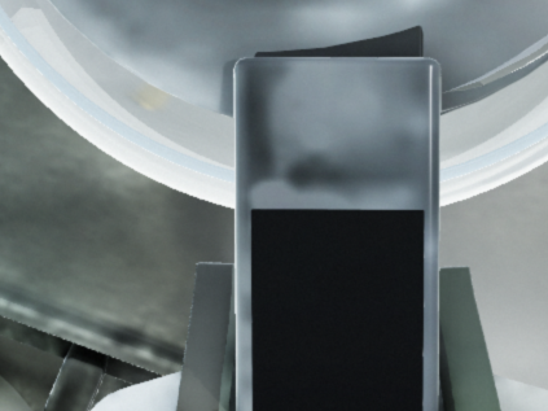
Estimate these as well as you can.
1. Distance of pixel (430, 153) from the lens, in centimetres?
~13.9 centimetres.
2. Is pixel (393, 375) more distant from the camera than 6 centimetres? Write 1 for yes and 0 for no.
1
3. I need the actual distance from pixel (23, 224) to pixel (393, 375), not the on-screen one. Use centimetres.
~15.8 centimetres.
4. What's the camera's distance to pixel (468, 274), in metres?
~0.172 metres.
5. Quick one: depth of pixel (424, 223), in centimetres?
~14.0 centimetres.
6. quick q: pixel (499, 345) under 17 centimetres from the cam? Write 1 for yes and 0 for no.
0
